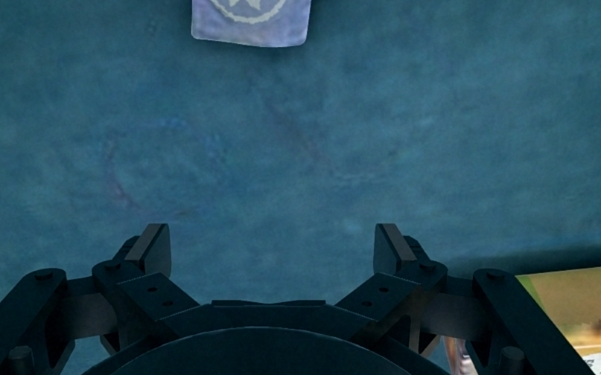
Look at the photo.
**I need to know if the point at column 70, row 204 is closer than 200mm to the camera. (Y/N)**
N

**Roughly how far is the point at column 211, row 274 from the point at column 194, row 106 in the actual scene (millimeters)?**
127mm

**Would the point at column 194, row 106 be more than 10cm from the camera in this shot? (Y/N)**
Y

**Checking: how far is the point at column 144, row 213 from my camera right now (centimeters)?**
32.2cm

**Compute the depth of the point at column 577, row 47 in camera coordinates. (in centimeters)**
26.1cm

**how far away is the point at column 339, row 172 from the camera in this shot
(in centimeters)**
30.3cm

